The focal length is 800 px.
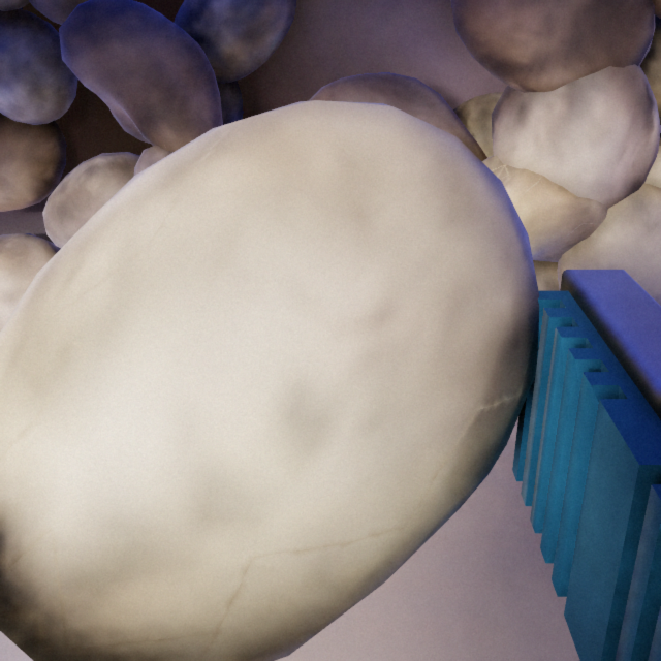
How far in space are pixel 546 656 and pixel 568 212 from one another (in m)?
0.128

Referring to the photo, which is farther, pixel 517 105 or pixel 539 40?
pixel 517 105

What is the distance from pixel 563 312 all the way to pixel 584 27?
0.178 meters

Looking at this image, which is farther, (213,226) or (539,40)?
(539,40)

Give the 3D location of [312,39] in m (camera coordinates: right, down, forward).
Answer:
(-0.006, -0.104, 0.285)

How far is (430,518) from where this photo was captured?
6.6cm

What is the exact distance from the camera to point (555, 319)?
0.225 ft

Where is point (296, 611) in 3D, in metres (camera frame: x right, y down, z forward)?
(-0.003, 0.022, 0.062)

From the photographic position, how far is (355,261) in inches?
2.38

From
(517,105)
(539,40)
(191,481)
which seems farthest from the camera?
(517,105)

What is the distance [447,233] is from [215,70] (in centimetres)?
23.8

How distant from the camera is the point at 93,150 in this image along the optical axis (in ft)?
1.095

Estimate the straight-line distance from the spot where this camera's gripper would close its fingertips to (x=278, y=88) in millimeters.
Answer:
240

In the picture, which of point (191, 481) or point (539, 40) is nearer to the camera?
point (191, 481)

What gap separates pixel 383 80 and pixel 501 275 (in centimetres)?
20.4

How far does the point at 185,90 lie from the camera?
258 millimetres

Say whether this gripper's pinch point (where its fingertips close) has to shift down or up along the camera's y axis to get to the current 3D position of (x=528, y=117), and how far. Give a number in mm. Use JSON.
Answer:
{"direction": "up", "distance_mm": 70}

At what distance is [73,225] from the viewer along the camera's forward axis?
305 millimetres

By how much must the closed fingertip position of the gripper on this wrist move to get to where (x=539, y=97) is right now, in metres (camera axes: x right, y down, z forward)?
(0.070, -0.075, 0.161)

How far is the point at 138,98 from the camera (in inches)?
10.01

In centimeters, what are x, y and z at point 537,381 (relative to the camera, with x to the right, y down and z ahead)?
(1.9, 0.5, 7.2)

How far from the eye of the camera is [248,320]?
0.057 m

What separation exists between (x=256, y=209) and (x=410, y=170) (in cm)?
1.4

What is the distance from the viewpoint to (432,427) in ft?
0.205

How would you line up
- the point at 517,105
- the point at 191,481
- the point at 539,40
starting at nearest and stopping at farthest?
the point at 191,481 < the point at 539,40 < the point at 517,105

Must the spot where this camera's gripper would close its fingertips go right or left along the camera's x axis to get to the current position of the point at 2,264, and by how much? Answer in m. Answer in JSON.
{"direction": "left", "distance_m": 0.131}
